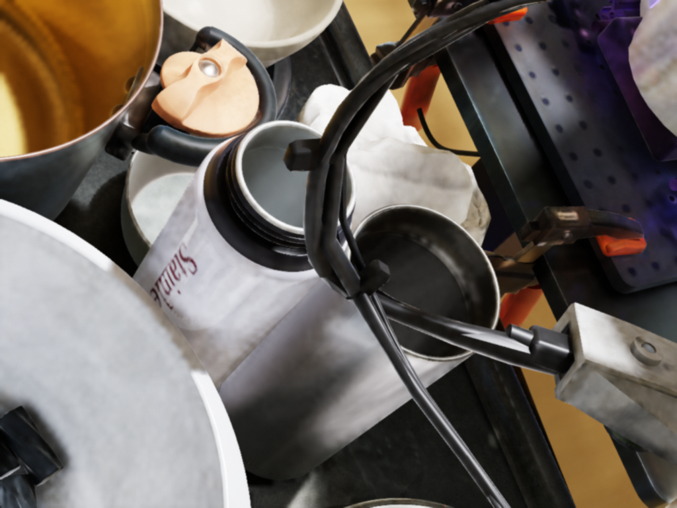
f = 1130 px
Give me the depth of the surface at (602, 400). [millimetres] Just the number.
417
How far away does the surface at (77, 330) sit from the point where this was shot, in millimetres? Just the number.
539
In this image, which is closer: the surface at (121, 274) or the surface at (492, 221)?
surface at (121, 274)
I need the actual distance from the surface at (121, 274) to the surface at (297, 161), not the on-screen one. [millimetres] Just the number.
177
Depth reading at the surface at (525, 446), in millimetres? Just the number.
717
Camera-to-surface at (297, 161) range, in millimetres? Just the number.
365
